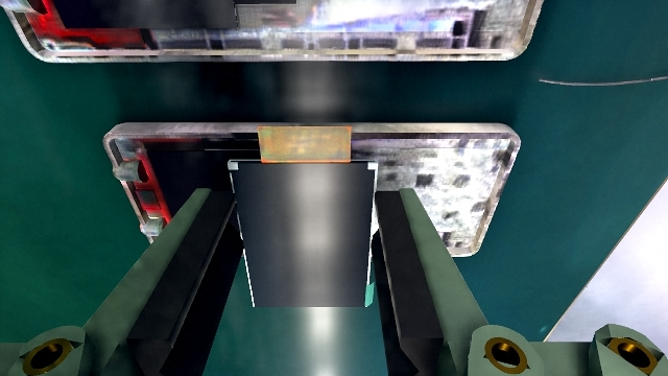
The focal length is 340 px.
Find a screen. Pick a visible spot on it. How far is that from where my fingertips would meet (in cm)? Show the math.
Where the fingertips would meet: at (306, 216), depth ≈ 10.9 cm
Screen: at (289, 232), depth ≈ 10.8 cm
Ahead = object depth - fingertip depth = 10.8 - 10.9 = -0.1 cm
Right of the fingertips ≈ -0.5 cm
Down from the fingertips ≈ 0.5 cm
Distance = sqrt(ahead^2 + right^2 + down^2) = sqrt((-0.1)^2 + (-0.5)^2 + 0.5^2) = 0.7 cm
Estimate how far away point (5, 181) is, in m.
0.128
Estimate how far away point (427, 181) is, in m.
0.119
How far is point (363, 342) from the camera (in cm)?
20.3
